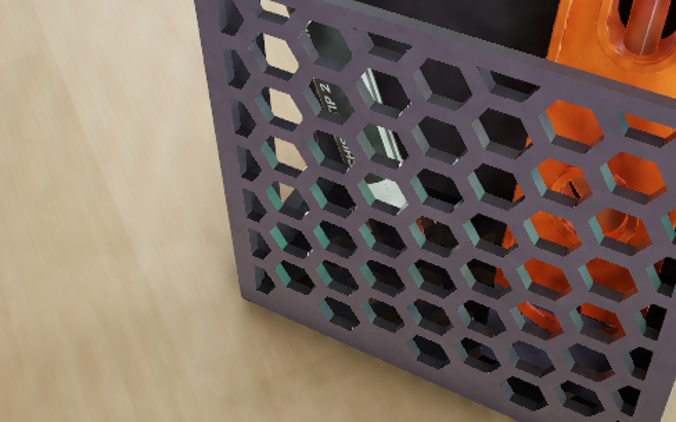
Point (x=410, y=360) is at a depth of 33 centimetres.
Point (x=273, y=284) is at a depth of 35 centimetres.
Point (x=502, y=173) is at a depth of 36 centimetres.
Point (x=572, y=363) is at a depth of 30 centimetres.
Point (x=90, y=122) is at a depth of 42 centimetres.
